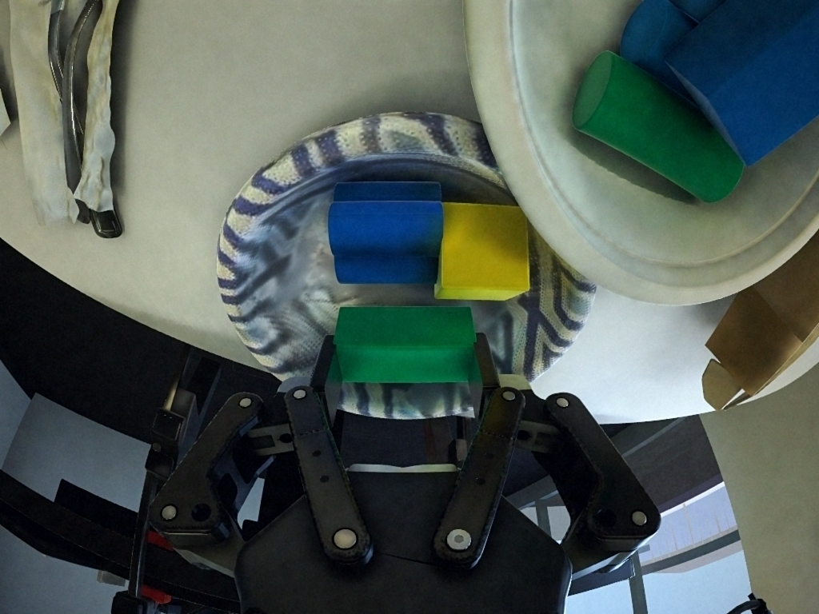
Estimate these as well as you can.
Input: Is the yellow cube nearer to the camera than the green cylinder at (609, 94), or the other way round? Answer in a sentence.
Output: It's the green cylinder.
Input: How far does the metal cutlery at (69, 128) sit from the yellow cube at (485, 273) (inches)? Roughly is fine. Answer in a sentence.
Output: My estimate is 7 inches.
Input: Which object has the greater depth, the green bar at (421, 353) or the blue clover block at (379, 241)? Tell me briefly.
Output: Looks like the green bar.
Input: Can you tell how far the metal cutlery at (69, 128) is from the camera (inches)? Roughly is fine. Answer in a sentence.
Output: It's 4 inches away.
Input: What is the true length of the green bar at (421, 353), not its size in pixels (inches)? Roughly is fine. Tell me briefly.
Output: Estimated 2 inches.
